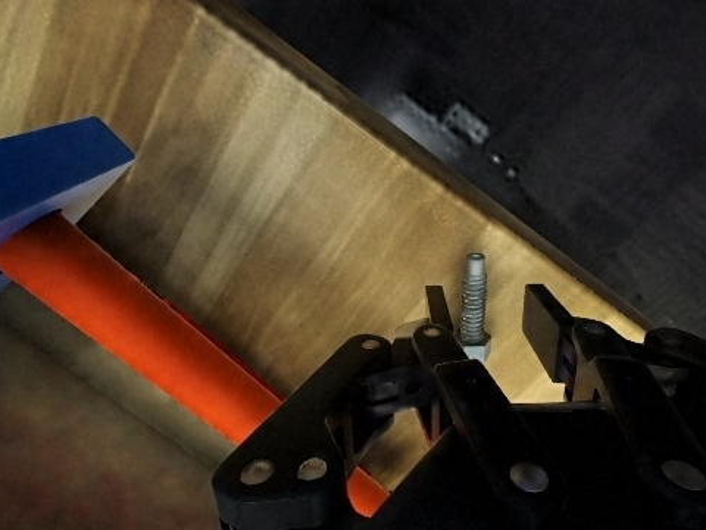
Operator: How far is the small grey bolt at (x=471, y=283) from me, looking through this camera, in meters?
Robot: 0.173 meters
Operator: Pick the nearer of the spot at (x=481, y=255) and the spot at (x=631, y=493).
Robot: The spot at (x=631, y=493)
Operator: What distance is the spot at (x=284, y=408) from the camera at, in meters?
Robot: 0.091 meters
